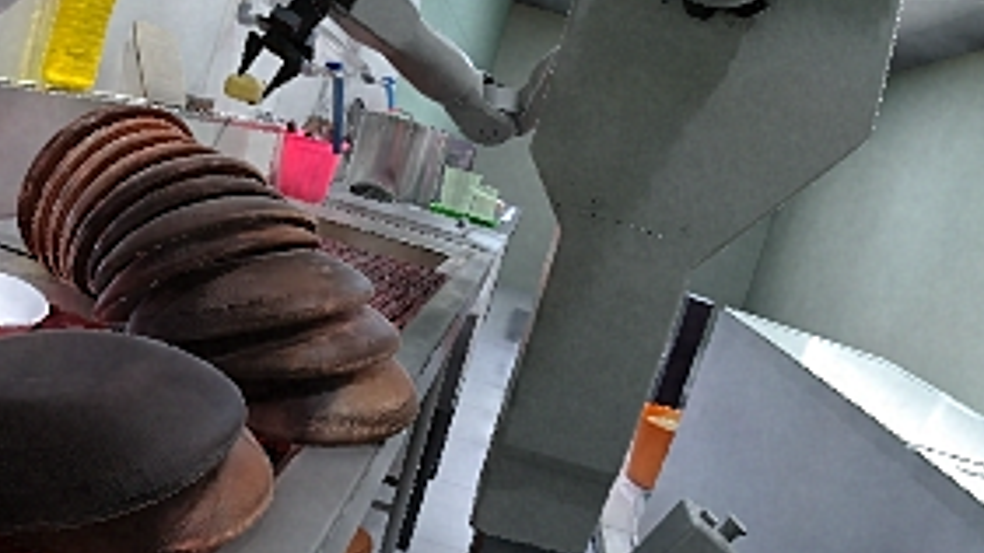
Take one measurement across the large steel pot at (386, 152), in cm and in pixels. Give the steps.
Actual size ≈ 27.7 cm
Opposite edges: (354, 142), (440, 167)
Size in pixels = √((440 - 354)² + (167 - 142)²) = 90 px
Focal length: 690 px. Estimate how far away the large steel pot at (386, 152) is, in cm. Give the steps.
Depth = focal length × actual size / size in pixels = 690 × 27.7 / 90 = 212.4 cm
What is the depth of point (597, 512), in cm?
82.1
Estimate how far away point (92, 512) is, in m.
0.222
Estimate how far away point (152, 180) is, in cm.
43.0
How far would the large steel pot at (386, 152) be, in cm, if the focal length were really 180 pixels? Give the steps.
Depth = focal length × actual size / size in pixels = 180 × 27.7 / 90 = 55.4 cm
